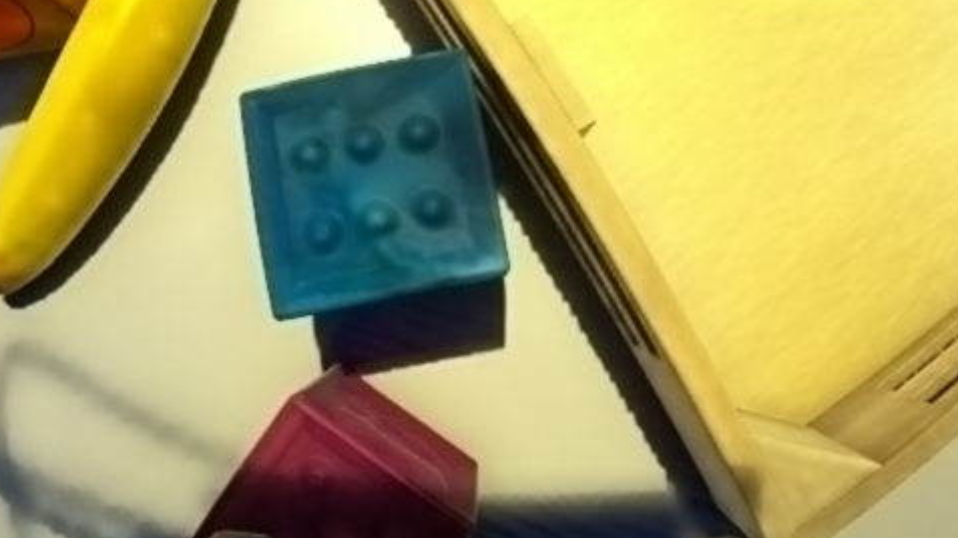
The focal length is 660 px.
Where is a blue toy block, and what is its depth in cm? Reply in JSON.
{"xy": [328, 161], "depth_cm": 14.5}
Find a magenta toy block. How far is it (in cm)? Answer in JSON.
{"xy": [374, 464], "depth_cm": 14.7}
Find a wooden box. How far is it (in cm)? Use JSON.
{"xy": [874, 131], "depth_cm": 19.2}
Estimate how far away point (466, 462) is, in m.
0.195
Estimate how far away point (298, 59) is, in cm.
19.4
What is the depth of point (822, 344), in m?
0.195
